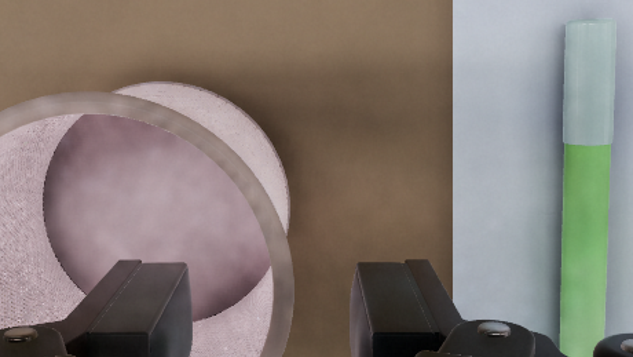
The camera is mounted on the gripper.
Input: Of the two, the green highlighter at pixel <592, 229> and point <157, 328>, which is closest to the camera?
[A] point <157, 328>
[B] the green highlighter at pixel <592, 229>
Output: A
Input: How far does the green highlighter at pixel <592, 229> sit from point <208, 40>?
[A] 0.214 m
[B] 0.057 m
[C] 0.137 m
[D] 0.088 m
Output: C
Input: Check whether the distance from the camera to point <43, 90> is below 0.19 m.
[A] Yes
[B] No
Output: B
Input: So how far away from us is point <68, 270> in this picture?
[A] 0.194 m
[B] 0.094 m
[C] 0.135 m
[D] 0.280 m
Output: D
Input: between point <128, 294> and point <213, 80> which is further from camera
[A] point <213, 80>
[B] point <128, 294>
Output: A
